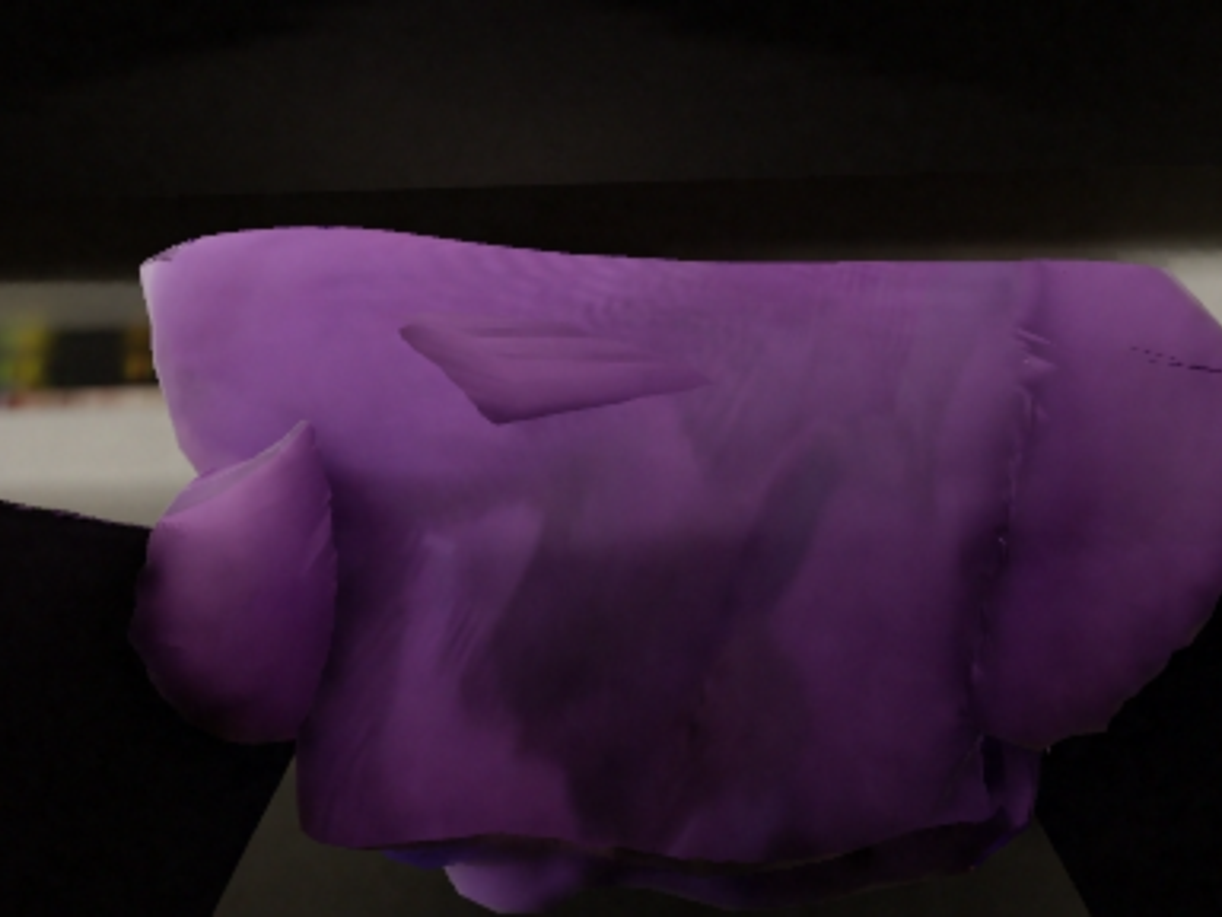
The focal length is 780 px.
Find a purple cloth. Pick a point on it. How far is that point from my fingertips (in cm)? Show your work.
Where the fingertips would meet: pixel (643, 539), depth ~ 7.9 cm
Purple cloth: pixel (580, 587), depth ~ 5.6 cm
Ahead = object depth - fingertip depth = 5.6 - 7.9 = -2.3 cm
Right of the fingertips ~ -0.4 cm
Down from the fingertips ~ 0.1 cm
Distance = sqrt(ahead**2 + right**2 + down**2) = sqrt((-2.3)**2 + (-0.4)**2 + 0.1**2) = 2.3 cm
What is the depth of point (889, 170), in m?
0.126
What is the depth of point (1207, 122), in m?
0.116
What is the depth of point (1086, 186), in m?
0.127
